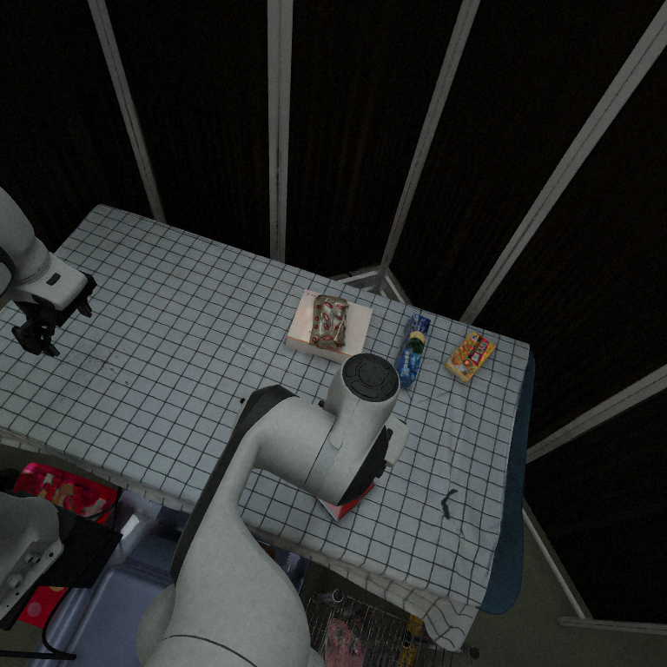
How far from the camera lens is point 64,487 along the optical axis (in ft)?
4.328

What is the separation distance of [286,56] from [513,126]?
0.599 m

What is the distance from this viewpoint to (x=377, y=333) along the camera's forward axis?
1.262 m

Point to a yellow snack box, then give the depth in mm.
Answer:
(468,352), 1239 mm

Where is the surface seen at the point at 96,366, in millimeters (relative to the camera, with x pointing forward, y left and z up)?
(1115, 596, -82)

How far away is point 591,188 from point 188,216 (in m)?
1.356

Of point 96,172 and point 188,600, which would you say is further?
point 96,172

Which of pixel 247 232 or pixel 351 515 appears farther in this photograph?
pixel 247 232

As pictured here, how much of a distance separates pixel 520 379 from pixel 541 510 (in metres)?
0.584

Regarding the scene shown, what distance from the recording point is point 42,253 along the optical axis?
64.5 centimetres

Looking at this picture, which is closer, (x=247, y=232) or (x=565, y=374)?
(x=565, y=374)

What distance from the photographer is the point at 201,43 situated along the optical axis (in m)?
1.104

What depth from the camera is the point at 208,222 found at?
1.707 metres

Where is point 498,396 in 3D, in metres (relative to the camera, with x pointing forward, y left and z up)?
(1.203, -0.449, -0.171)

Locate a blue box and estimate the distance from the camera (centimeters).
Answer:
[411,358], 116.8 centimeters

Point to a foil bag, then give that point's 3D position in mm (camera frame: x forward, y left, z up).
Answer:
(323, 336), at (1148, 26, -8)

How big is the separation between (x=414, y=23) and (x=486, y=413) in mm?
1030

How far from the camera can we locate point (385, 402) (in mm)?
506

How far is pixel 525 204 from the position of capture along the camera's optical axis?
117.5cm

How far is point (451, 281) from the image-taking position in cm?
162.9
